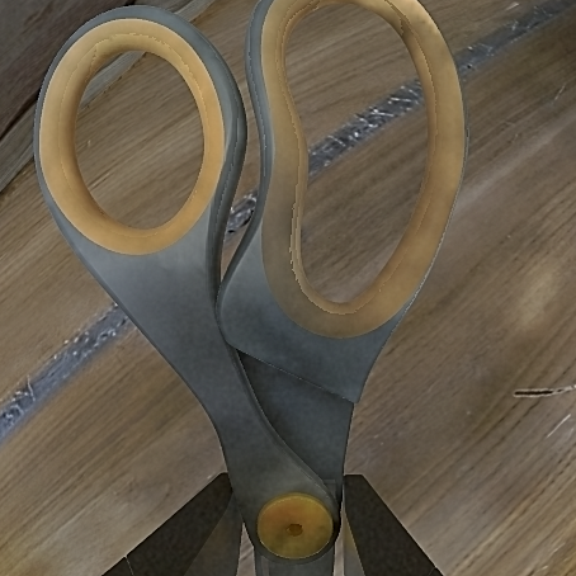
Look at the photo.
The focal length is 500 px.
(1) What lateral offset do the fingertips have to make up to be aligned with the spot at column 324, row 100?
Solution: right by 0.2 inches
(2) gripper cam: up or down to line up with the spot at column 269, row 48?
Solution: up
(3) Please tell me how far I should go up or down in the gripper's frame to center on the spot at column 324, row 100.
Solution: up by 4.0 inches
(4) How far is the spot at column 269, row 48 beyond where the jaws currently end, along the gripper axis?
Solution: 0.2 inches
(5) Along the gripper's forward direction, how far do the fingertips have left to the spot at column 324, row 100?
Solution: 10.4 inches
